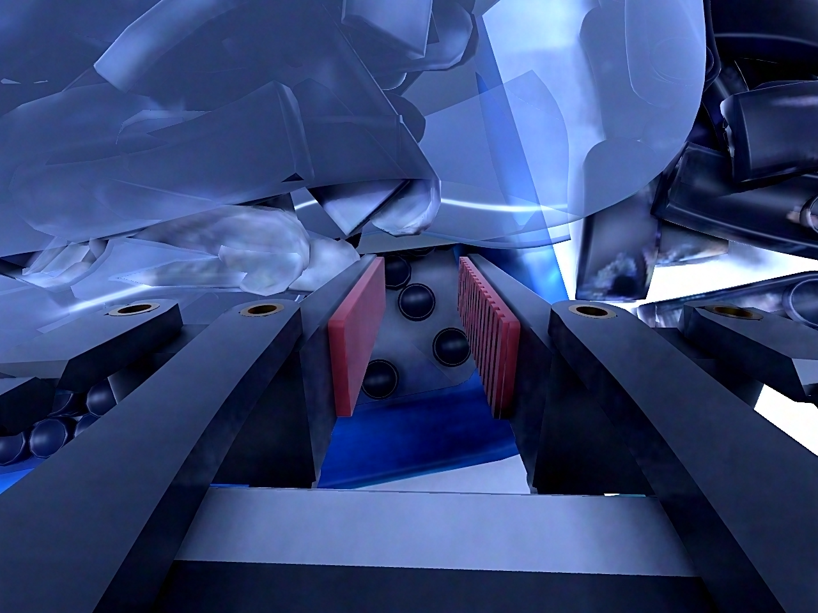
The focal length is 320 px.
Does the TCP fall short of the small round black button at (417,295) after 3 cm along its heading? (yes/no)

No

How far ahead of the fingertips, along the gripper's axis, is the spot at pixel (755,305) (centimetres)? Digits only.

1.2

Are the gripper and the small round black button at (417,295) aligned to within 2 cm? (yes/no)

Yes

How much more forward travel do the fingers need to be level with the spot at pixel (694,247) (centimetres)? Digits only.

2.0

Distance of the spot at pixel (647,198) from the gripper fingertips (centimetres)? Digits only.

10.3

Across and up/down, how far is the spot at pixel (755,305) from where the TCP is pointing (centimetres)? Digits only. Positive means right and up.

[14.2, -1.1]

